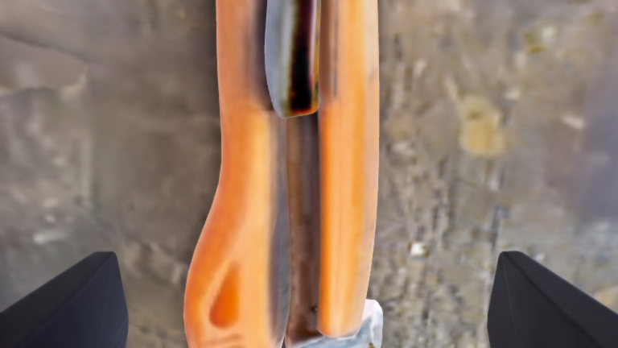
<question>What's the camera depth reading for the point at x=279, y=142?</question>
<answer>Approx. 142 millimetres</answer>
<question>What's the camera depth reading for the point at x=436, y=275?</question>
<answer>Approx. 182 millimetres</answer>
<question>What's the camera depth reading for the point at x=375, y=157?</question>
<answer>Approx. 145 millimetres</answer>
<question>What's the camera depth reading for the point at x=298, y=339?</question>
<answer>Approx. 172 millimetres</answer>
